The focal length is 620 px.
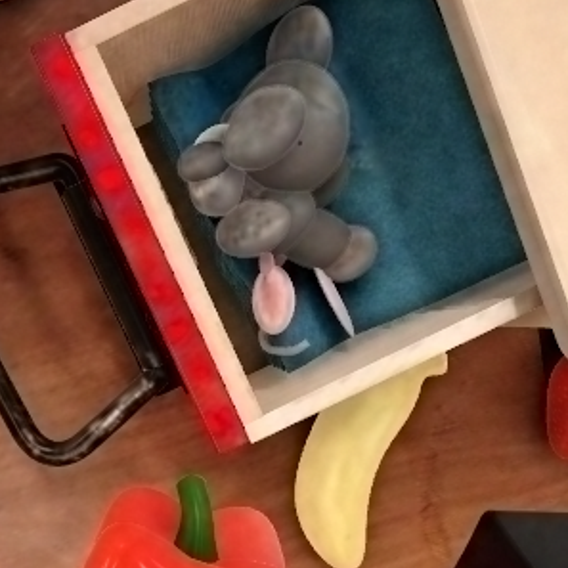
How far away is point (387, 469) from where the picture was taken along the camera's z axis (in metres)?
0.254

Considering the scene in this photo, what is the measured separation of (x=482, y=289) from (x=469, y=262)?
10mm

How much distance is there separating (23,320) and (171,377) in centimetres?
7.2

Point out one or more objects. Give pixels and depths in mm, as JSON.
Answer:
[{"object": "wooden drawer", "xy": [144, 285], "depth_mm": 156}, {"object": "grey plush toy", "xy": [293, 136], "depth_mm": 168}]

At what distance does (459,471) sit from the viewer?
0.850 ft

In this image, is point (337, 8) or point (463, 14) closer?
point (463, 14)

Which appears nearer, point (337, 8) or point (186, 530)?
point (186, 530)

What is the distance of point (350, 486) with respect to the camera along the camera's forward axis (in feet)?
0.732

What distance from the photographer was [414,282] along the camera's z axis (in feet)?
0.677

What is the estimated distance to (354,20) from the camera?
0.204m

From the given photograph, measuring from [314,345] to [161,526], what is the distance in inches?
3.43

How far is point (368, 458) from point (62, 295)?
131mm

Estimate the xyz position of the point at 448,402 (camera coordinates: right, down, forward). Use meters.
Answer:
(0.065, 0.050, 0.260)

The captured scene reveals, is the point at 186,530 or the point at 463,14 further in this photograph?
the point at 463,14

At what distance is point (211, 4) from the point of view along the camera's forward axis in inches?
6.75

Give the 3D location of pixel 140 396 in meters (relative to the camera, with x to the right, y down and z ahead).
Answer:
(-0.046, 0.037, 0.192)

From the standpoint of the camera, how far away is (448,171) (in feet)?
0.677

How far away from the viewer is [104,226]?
18.8cm
